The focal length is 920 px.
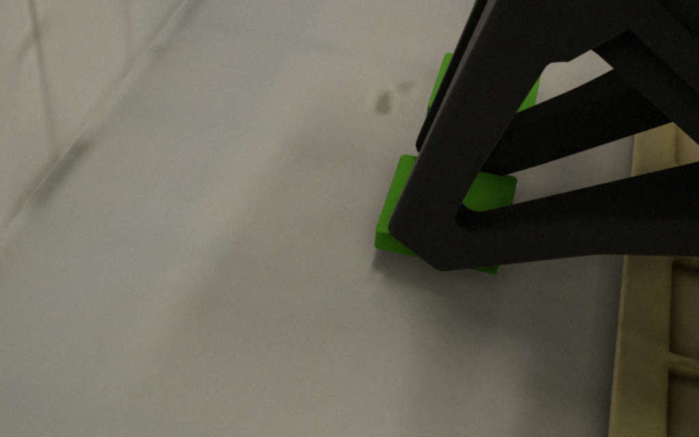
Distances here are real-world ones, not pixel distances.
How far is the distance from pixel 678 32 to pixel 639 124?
68 millimetres

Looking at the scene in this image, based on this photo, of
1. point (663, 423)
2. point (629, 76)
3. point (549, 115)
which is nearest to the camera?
point (629, 76)

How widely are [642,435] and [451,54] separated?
4.52 inches

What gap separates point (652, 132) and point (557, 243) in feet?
0.242

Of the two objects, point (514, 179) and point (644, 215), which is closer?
point (644, 215)

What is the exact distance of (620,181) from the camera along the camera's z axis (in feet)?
0.505

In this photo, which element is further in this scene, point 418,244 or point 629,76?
point 418,244

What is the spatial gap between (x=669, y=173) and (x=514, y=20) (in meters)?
0.045

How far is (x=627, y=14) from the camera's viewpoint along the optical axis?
0.111 meters

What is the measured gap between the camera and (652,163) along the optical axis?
0.210m

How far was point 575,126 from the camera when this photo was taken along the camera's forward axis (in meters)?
0.180

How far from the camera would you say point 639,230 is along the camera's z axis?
14.6 centimetres

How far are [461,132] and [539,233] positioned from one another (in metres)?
0.025

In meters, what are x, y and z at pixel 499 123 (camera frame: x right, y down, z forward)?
(0.023, -0.014, 0.140)

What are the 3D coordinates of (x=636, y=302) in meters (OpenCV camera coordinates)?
(0.056, 0.016, 0.179)

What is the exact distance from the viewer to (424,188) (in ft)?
0.527

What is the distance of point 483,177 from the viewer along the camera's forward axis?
7.55 inches

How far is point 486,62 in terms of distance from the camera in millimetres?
130

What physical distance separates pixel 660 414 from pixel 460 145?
59 millimetres

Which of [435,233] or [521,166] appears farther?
[521,166]

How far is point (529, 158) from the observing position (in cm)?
18.8

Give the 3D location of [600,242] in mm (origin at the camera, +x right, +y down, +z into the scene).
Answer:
(42, 4, 153)

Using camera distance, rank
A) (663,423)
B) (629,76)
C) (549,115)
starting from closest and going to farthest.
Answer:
(629,76) → (663,423) → (549,115)
